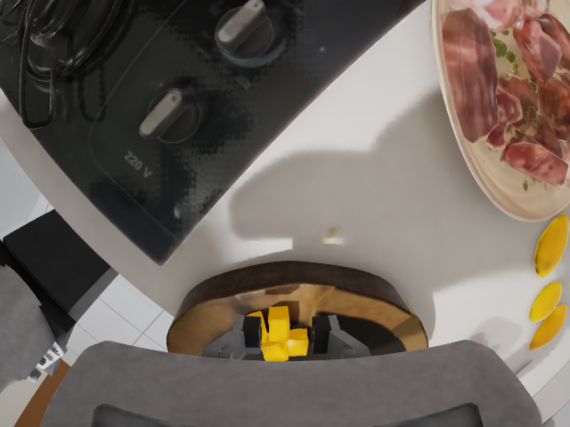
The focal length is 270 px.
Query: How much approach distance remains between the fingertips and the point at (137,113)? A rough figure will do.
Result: 5 centimeters
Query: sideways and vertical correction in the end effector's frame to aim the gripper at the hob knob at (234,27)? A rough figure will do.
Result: left 3 centimeters, up 17 centimeters
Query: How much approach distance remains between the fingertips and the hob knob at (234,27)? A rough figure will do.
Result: 1 centimeter
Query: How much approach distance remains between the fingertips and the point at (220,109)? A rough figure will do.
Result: 5 centimeters
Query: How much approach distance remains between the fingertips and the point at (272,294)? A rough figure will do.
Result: 3 centimeters
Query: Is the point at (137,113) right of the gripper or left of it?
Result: left
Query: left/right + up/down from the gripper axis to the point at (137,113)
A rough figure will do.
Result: left 11 centimeters, up 13 centimeters
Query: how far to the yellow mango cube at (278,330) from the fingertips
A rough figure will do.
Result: 2 centimeters
